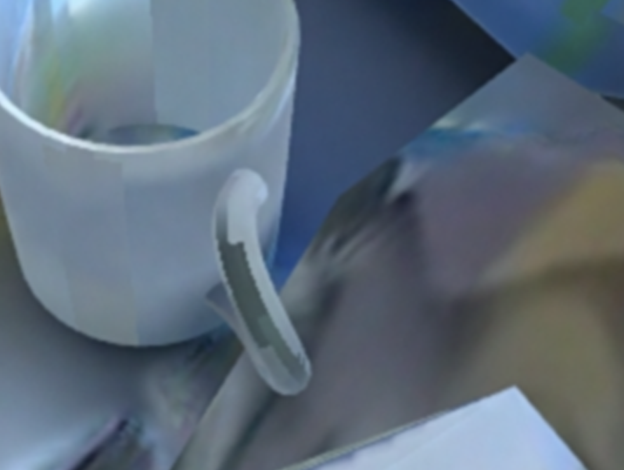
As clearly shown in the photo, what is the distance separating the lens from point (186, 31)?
14.36 inches

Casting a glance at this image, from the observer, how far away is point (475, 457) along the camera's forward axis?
8.73 inches

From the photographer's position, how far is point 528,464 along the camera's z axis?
8.79 inches

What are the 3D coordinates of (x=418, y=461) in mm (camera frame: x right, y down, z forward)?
(17, 36, 220)

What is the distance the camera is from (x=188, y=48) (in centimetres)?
37.0

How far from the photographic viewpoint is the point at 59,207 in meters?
0.32

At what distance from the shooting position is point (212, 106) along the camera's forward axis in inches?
15.25

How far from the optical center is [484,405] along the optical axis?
22.4cm

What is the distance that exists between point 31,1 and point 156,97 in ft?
0.20

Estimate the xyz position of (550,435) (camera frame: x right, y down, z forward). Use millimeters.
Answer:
(40, 34, 229)

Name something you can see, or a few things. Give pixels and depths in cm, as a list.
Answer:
- white mug (148,175): 29.9 cm

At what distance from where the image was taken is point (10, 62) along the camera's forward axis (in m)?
0.34
